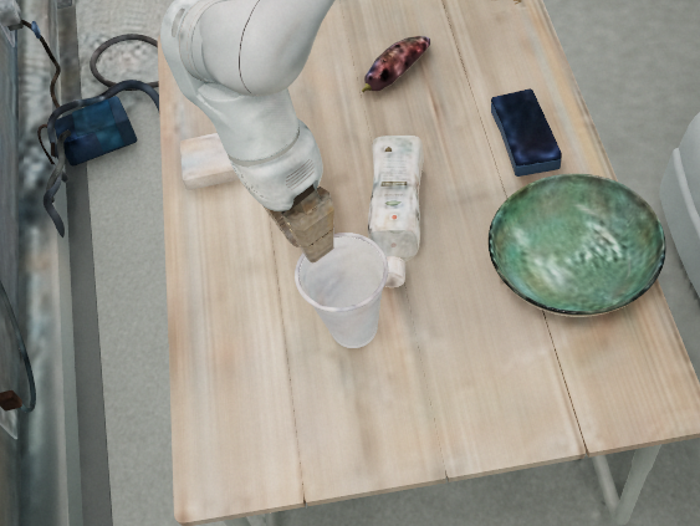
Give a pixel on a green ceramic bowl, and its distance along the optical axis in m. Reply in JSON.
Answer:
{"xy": [542, 248], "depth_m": 1.131}

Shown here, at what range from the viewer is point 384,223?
3.666 ft

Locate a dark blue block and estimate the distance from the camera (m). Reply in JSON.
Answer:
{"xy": [537, 138], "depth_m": 1.202}

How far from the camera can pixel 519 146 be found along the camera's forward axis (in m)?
1.199

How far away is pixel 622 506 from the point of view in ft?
4.227

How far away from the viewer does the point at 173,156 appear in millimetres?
1304

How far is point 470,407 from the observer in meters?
1.033

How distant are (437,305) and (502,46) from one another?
1.487ft

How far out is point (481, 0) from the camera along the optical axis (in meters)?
1.409

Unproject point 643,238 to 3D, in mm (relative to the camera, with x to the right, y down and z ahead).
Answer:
(353, -30, 1103)

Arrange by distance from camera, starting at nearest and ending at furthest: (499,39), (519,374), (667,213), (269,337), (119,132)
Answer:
(519,374), (269,337), (499,39), (667,213), (119,132)

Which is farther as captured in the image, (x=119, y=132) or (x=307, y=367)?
(x=119, y=132)

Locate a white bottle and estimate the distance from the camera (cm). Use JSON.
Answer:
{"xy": [396, 185], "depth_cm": 114.9}

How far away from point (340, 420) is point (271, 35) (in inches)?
18.21

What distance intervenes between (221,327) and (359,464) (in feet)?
0.830

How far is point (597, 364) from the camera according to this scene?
3.424 ft

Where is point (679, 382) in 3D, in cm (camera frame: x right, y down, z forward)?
(36.7, 13.3, 102.0)

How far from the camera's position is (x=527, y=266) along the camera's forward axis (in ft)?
3.670

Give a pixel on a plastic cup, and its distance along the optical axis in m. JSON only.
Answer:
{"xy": [361, 264], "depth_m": 1.057}

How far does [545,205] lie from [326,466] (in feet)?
1.400

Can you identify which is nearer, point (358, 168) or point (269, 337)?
point (269, 337)
